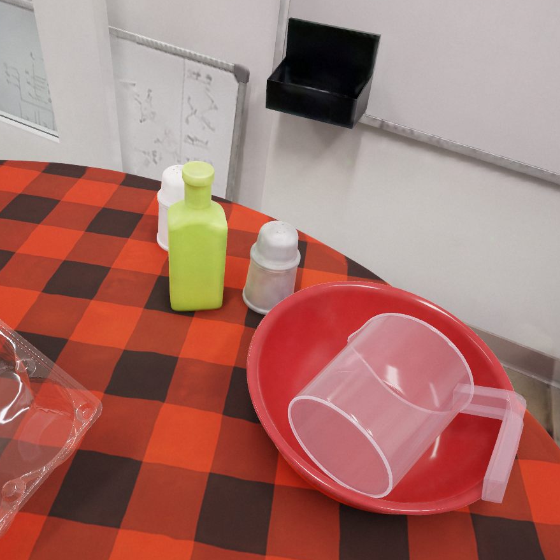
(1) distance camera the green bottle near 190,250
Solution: Roughly 339 mm from the viewpoint.
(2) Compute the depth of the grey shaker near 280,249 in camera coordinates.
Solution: 351 mm or so.
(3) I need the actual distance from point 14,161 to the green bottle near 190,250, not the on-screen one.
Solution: 285 mm
